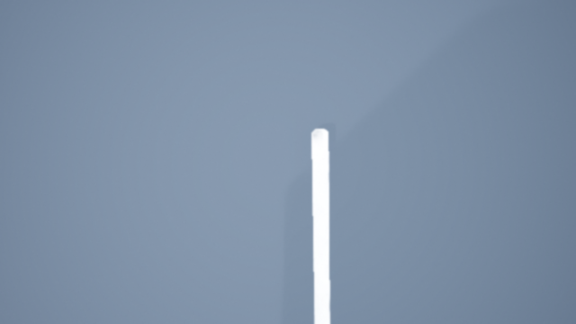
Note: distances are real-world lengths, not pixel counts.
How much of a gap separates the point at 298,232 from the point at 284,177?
1.1 cm

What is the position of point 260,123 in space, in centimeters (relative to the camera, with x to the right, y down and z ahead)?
(-0.5, -0.7, 9.5)

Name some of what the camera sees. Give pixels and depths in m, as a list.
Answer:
- thin silver rod (319, 133): 0.092 m

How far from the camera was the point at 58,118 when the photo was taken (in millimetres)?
96

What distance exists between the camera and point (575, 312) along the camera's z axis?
0.104 meters

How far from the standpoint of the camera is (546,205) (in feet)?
0.321

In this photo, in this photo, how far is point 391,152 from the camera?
0.314 ft

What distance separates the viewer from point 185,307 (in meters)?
0.106

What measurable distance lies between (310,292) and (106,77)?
56 mm

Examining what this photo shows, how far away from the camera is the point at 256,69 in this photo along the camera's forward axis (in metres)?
0.092

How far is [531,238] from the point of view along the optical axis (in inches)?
3.93

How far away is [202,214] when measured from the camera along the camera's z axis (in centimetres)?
10.0

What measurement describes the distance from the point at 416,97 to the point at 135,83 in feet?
0.165

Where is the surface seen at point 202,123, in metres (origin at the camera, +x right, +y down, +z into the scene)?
(-0.016, -0.007, 0.095)
